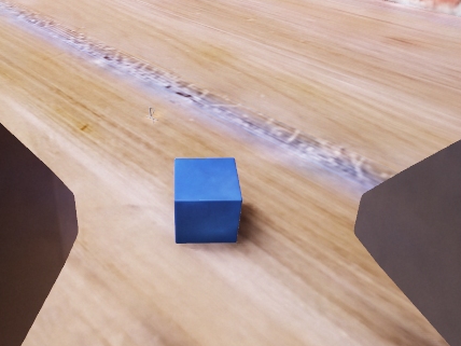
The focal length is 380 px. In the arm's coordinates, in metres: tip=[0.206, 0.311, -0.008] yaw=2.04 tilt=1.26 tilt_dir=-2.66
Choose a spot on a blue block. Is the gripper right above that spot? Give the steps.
Blue block: pixel (198, 221)
Going straight down, the gripper lands at: (208, 312)
Offset right in the picture ~ -0.003 m
Offset up in the picture ~ 0.030 m
Picture right, in the arm's axes = (cos(yaw), sin(yaw)) = (cos(2.04), sin(2.04)) = (-0.452, 0.892)
Picture up, in the arm's axes = (-sin(yaw), cos(yaw)) = (-0.892, -0.452)
Move = offset right * picture right + offset up * picture up = -0.003 * (-0.452, 0.892) + 0.030 * (-0.892, -0.452) = (-0.025, -0.016) m
Target = tip + move = (0.206, 0.311) + (-0.025, -0.016) = (0.181, 0.295) m
Length of the move = sqrt((-0.025)**2 + (-0.016)**2) = 0.030 m
Lined up (within 0.02 m)? 0.030 >= 0.02, so no
